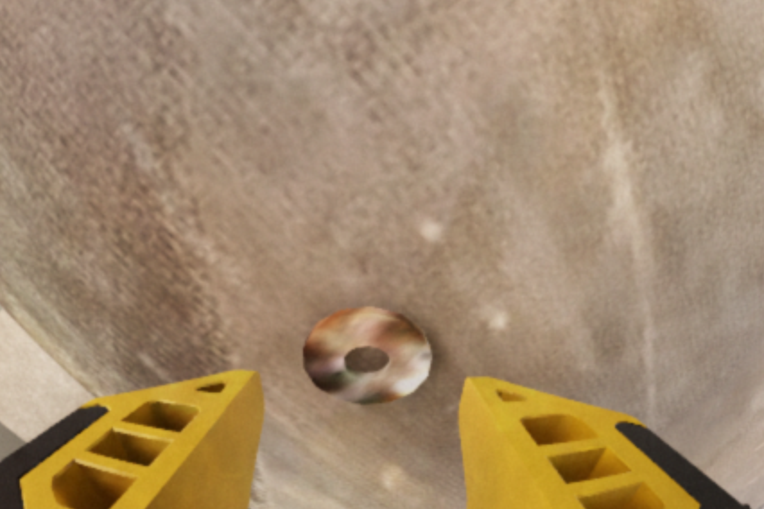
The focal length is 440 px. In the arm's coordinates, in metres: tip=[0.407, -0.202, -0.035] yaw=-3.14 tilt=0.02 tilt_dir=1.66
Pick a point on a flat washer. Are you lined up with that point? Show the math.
Flat washer: pixel (336, 343)
Going straight down, the gripper lands at: (360, 360)
Offset right in the picture: about -0.005 m
Offset up in the picture: about 0.008 m
Picture right, in the arm's axes = (cos(yaw), sin(yaw)) = (cos(-3.14), sin(-3.14)) = (-1.000, -0.002)
Picture up, in the arm's axes = (-sin(yaw), cos(yaw)) = (0.002, -1.000)
Move = offset right * picture right + offset up * picture up = -0.005 * (-1.000, -0.002) + 0.008 * (0.002, -1.000) = (0.005, -0.008) m
Target = tip + move = (0.407, -0.202) + (0.005, -0.008) = (0.412, -0.210) m
Distance to move = sqrt(0.005^2 + (-0.008)^2) = 0.009 m
Lined up (within 0.02 m)? 0.009 < 0.02, so yes
